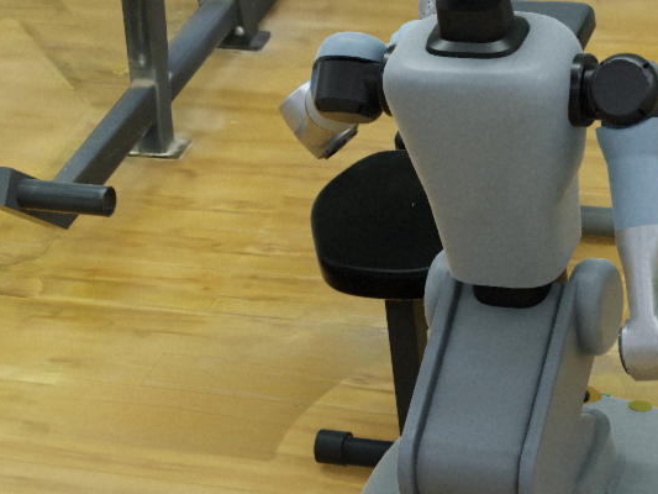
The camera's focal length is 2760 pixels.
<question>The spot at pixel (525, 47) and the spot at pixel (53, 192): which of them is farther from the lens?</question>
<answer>The spot at pixel (53, 192).</answer>
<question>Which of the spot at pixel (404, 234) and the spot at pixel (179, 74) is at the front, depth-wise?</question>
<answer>The spot at pixel (404, 234).</answer>
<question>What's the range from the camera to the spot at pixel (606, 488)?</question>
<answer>Around 4.11 meters.</answer>
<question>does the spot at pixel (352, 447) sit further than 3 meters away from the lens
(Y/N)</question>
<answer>Y.</answer>
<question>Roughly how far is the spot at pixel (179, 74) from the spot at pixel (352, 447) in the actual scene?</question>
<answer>Around 1.27 meters.</answer>
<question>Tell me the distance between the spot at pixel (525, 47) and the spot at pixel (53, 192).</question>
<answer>Around 1.55 meters.</answer>
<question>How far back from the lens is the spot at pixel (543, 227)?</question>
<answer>Around 3.89 meters.</answer>
